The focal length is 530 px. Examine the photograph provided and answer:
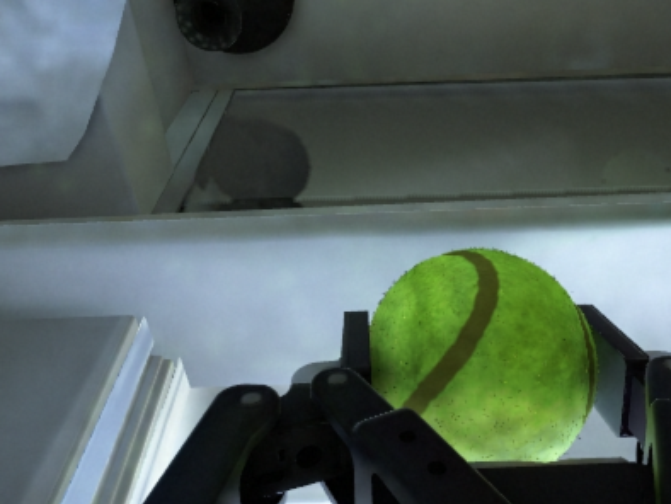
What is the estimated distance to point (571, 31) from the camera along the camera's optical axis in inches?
16.49

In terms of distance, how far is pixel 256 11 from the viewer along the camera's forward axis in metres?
0.402

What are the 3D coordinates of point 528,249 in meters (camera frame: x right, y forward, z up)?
(0.073, 0.198, 0.001)

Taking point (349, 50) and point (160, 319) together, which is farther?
point (349, 50)

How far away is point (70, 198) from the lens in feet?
0.908

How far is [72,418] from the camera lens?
18.5 centimetres

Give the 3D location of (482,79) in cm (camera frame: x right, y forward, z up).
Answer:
(12.3, 43.1, 14.4)

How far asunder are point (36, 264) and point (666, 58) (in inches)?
18.95

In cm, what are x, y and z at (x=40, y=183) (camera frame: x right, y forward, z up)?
(-14.7, 27.2, 3.5)

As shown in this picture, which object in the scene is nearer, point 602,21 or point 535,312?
point 535,312

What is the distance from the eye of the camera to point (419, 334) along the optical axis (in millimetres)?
128

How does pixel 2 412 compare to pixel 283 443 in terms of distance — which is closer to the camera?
pixel 283 443

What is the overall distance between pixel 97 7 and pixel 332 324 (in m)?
0.159

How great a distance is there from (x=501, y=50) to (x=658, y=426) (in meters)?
0.401

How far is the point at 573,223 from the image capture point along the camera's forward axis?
19.1 cm

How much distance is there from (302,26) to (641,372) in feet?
1.245

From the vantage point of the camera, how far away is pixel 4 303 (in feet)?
0.724

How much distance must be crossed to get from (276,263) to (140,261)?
2.03 inches

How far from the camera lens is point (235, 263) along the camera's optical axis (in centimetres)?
20.5

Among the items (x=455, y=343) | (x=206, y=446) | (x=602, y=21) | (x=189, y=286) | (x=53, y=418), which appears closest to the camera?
(x=206, y=446)

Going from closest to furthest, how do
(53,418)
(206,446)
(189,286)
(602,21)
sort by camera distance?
1. (206,446)
2. (53,418)
3. (189,286)
4. (602,21)

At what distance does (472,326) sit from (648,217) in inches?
4.37

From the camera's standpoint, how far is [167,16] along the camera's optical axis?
0.397m
